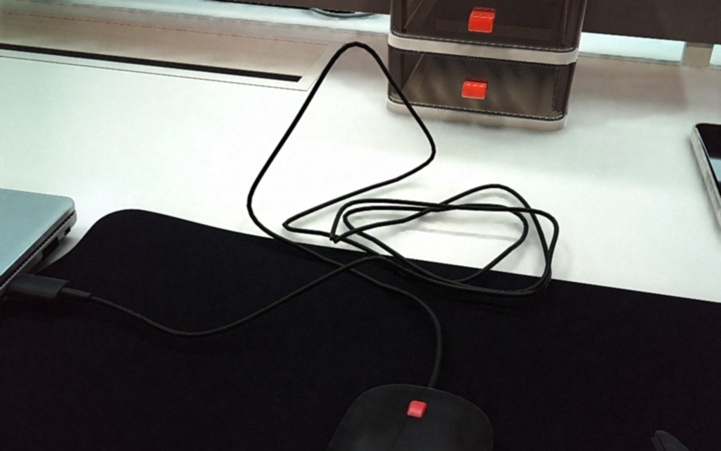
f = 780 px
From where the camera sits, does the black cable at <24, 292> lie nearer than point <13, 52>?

Yes

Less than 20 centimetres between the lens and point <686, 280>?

No

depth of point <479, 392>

About 32.9 centimetres

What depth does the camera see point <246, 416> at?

About 31.5 centimetres

